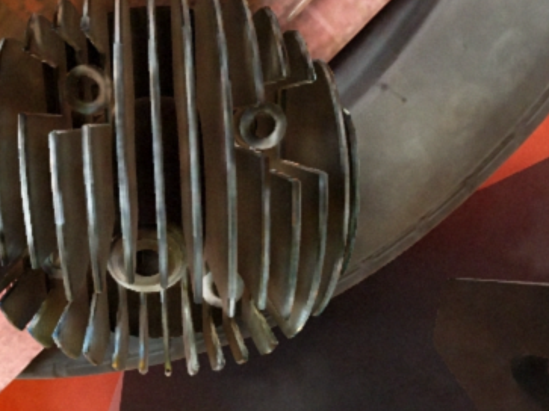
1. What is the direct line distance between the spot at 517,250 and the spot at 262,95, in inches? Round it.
Roughly 12in.
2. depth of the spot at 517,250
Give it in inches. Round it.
Roughly 13in.
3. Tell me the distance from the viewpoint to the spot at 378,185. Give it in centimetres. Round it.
Roughly 19cm.
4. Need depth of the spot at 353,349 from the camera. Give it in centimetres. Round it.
Roughly 29cm.
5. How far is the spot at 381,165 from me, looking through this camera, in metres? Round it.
Roughly 0.19m.
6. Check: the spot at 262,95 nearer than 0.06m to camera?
No.
